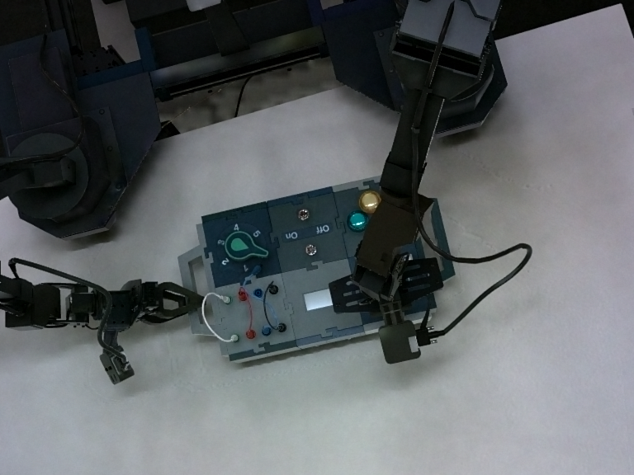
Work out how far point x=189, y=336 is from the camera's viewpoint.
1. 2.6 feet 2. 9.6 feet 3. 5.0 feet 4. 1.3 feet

3

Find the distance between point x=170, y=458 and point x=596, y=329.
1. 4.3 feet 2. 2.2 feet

2

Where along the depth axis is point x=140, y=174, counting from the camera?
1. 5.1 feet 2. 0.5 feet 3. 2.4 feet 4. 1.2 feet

1

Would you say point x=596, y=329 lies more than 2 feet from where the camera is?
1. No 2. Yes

2

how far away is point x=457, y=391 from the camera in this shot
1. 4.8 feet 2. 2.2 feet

1

